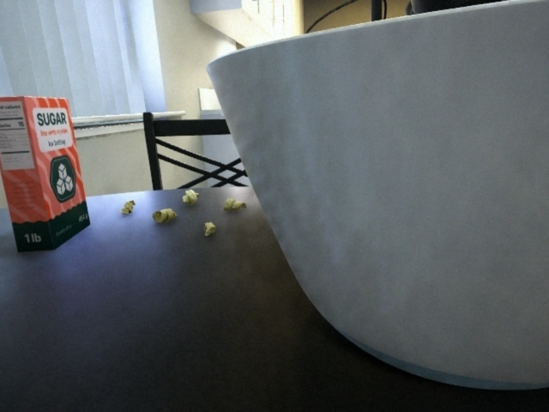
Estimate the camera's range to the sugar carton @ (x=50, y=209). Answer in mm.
~408 mm
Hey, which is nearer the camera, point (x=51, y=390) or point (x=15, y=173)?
point (x=51, y=390)
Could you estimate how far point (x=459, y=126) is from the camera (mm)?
~94 mm
